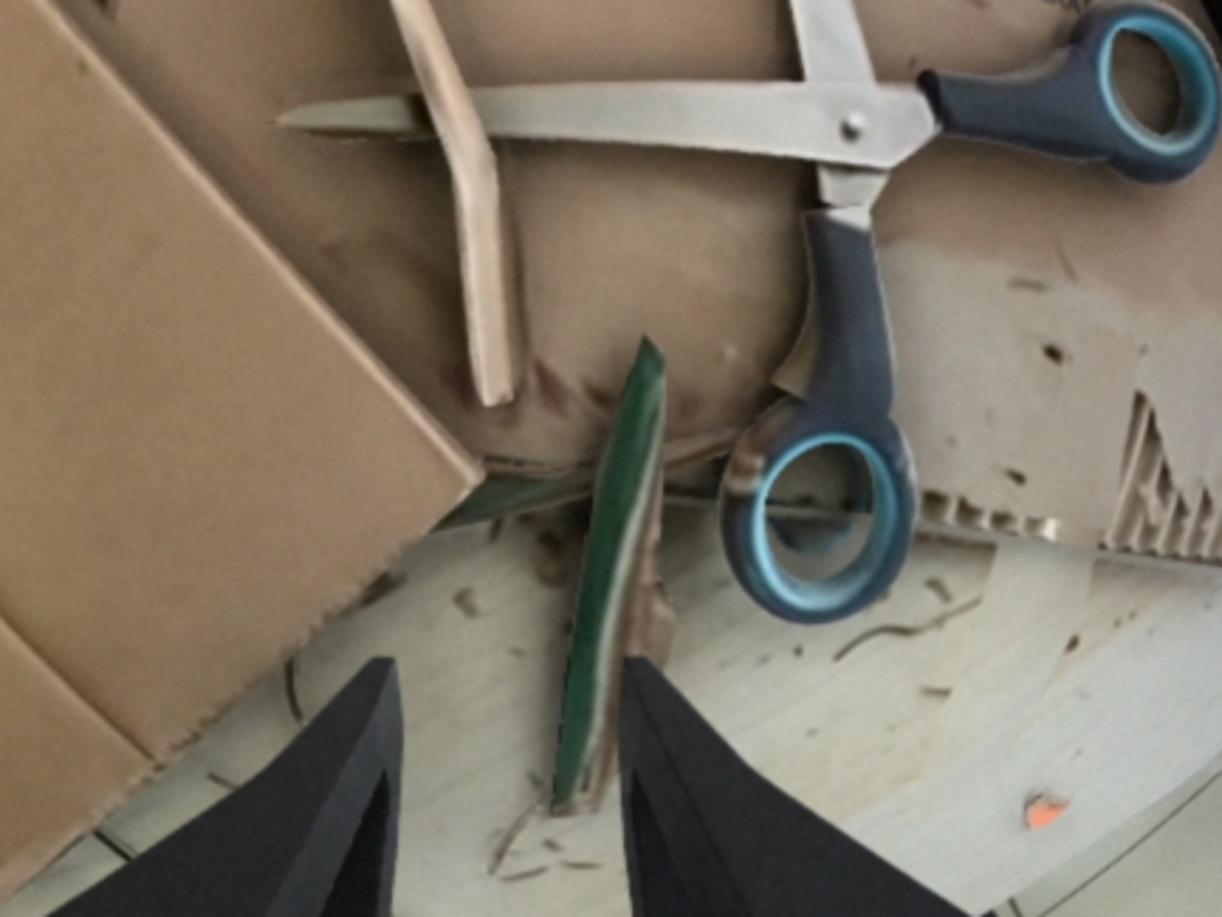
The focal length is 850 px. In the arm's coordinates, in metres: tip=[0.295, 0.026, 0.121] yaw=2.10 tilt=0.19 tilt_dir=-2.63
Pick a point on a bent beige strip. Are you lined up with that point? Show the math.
Bent beige strip: pixel (444, 77)
Where the gripper would land: (510, 583)
Offset right in the image ≈ -0.009 m
Offset up in the image ≈ 0.078 m
Image right, in the arm's axes = (cos(yaw), sin(yaw)) = (cos(2.10), sin(2.10)) = (-0.505, 0.863)
Image up, in the arm's axes = (-sin(yaw), cos(yaw)) = (-0.863, -0.505)
Move = offset right · image right + offset up · image up = -0.009 · (-0.505, 0.863) + 0.078 · (-0.863, -0.505) = (-0.063, -0.047) m
New position = tip + move = (0.295, 0.026) + (-0.063, -0.047) = (0.232, -0.021) m
Distance to move = √((-0.063)² + (-0.047)²) = 0.079 m
Lined up (within 0.02 m)? 0.079 ≥ 0.02, so no
